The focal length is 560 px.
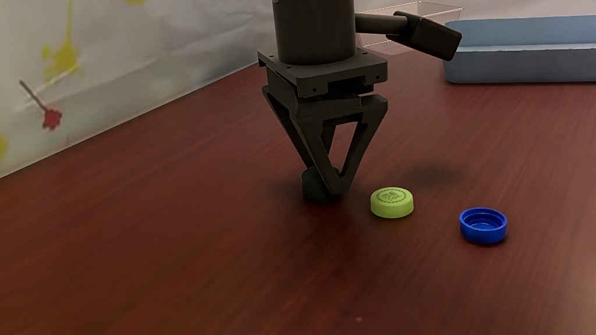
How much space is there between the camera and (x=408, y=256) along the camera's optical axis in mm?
359

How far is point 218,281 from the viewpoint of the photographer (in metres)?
0.354

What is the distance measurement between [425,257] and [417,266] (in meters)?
0.012

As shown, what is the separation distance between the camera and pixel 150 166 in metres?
0.531

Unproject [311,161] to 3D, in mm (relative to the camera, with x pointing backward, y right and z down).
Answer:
(-465, 11, -5)

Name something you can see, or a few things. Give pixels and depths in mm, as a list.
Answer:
- yellow green bottle cap (386, 208): 401 mm
- blue bottle cap (486, 231): 359 mm

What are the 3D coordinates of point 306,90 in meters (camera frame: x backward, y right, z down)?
(-0.359, 0.005, -0.049)

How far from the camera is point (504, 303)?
0.311 m

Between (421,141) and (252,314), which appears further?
(421,141)

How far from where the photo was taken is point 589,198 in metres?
0.405

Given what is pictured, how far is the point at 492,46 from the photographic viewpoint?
2.636 feet

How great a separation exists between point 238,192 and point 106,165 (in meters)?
0.158

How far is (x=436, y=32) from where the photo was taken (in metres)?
0.409

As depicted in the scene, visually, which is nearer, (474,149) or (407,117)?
(474,149)

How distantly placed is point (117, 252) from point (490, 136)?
13.44 inches

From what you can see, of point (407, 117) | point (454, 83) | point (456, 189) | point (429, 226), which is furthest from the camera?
point (454, 83)

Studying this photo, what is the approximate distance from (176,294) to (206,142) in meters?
0.250

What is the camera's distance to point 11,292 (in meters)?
0.363
